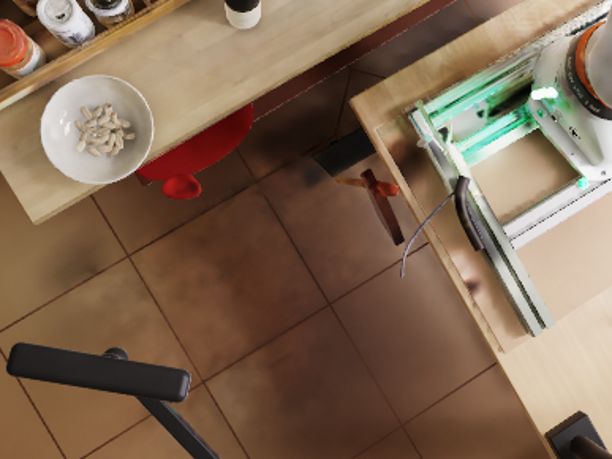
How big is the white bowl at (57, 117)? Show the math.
Physical span ≈ 14.5 cm
Edge pixels: (57, 169), (135, 90)
Span in pixels = sqrt((135 - 57)^2 + (169 - 90)^2) = 111 px
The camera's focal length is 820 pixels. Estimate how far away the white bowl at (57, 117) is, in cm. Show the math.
Depth = focal length * physical span / span in pixels = 820 * 14.5 / 111 = 107.1 cm
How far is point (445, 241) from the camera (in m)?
1.25
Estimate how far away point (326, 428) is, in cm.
204.2
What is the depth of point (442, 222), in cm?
124.6
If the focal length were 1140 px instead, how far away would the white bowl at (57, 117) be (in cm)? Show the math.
Depth = focal length * physical span / span in pixels = 1140 * 14.5 / 111 = 148.9 cm
